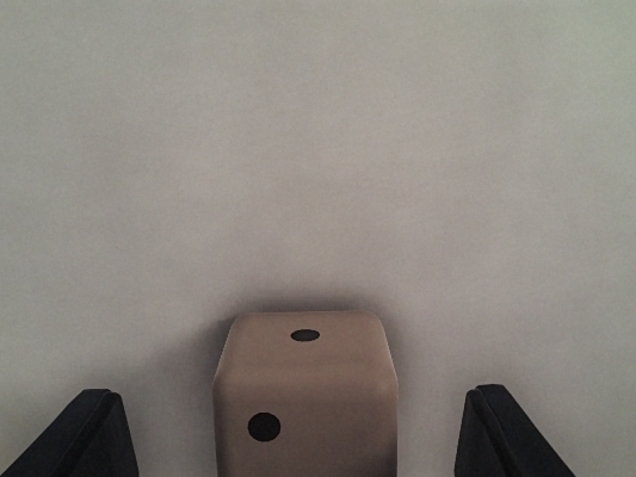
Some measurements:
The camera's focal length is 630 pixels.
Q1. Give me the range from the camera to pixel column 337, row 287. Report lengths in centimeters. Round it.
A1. About 12 cm.

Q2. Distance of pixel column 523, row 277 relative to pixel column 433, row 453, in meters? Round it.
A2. About 0.04 m.

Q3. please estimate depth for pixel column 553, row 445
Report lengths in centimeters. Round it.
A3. About 13 cm.

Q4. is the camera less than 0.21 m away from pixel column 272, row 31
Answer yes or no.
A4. Yes.

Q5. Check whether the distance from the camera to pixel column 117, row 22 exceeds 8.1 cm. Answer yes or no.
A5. Yes.

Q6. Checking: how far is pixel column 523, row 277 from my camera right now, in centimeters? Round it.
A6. About 12 cm.

